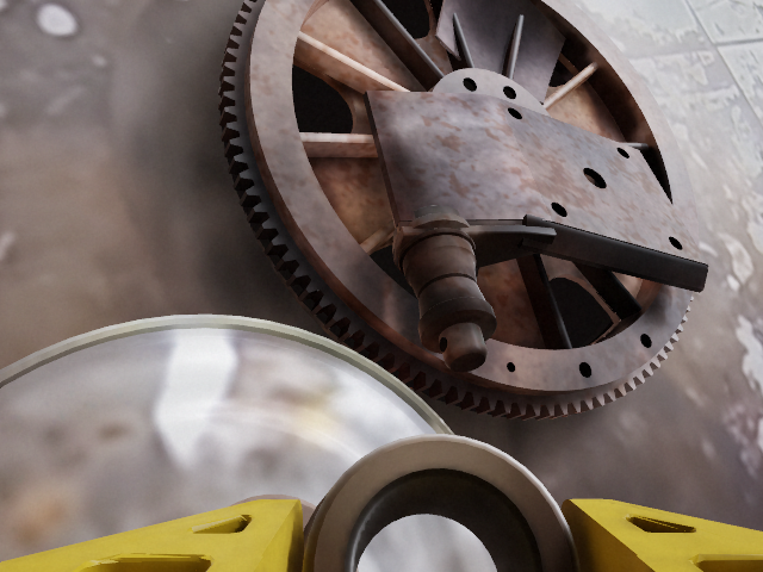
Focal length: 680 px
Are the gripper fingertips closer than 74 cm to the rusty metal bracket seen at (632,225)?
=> yes
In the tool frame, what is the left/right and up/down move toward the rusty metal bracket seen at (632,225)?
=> right 13.3 cm / down 3.2 cm
